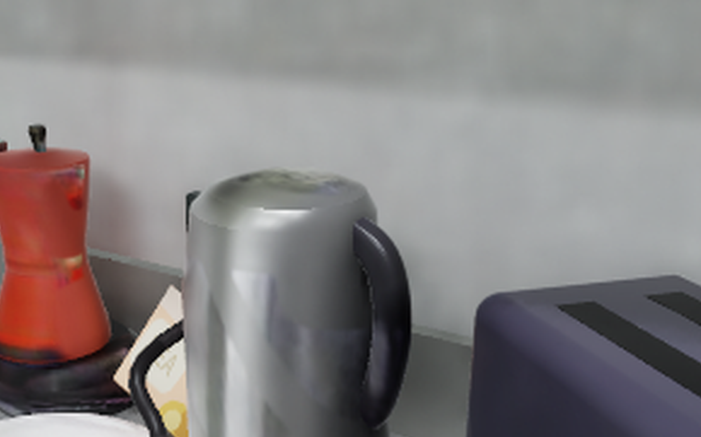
the steel kettle at (279,274)/the spot at pixel (10,204) farther from lens	spot at pixel (10,204)
the red moka pot at (37,290) z-depth (inches)	30.4
sensor-to-spot at pixel (218,71) distance (inches)	31.4
the spot at pixel (117,411) depth from viewpoint (inches)	30.9
viewer distance to the spot at pixel (363,20) (inches)	28.3
depth to the spot at pixel (226,30) (inches)	30.8
the spot at pixel (269,73) camera distance (inches)	30.4
the spot at pixel (315,148) depth (inches)	30.2
